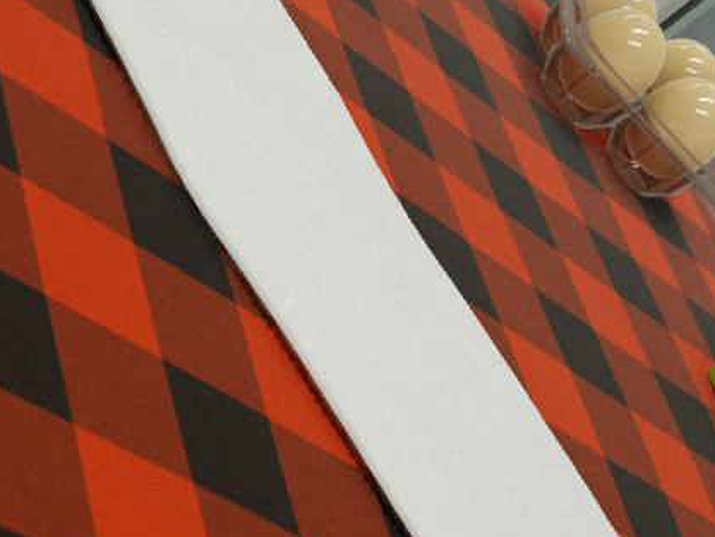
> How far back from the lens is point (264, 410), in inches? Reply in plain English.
Point (264, 410) appears at a camera distance of 22.2 inches.
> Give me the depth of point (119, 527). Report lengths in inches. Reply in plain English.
The depth of point (119, 527) is 18.7 inches.
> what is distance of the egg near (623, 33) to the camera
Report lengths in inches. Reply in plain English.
As far as I can tell, the egg near (623, 33) is 37.6 inches from the camera.
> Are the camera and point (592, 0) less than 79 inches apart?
yes
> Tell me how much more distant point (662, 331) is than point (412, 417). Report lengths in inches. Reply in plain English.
Subtracting the depth of point (412, 417) from that of point (662, 331) gives 10.5 inches.
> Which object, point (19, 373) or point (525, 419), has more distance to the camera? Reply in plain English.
Ranking point (19, 373) and point (525, 419) by depth, the farther comes out as point (525, 419).
